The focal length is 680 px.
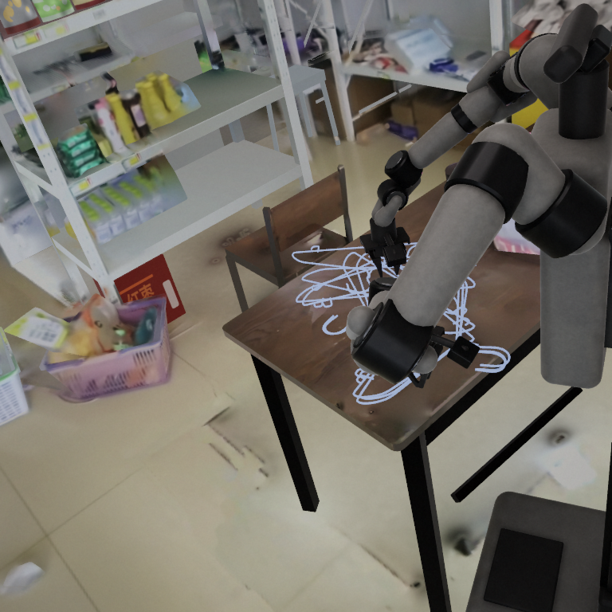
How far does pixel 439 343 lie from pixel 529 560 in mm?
768

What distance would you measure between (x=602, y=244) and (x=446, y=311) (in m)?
0.623

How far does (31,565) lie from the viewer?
2101mm

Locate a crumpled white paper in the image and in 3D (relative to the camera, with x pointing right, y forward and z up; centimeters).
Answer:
[33,571], at (-83.1, 208.7, -81.1)

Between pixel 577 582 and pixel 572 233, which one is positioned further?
pixel 577 582

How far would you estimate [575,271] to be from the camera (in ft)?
3.181

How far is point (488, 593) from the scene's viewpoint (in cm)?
158.4

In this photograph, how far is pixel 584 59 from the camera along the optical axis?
33.28 inches

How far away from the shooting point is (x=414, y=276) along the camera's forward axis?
2.546 ft

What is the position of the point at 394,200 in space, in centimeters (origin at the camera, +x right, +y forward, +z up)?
(18.6, 144.4, 22.3)

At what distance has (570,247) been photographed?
2.702ft

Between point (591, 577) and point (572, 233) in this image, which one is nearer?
point (572, 233)

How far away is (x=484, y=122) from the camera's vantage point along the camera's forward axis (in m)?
1.356

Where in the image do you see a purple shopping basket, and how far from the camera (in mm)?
[142, 356], 2648 mm

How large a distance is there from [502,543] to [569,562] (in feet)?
0.508

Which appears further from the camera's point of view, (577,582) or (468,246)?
(577,582)

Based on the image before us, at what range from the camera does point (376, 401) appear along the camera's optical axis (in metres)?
1.367

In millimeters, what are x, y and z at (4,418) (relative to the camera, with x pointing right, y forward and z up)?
(-1219, 2764, -456)

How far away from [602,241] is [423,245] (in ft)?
1.023
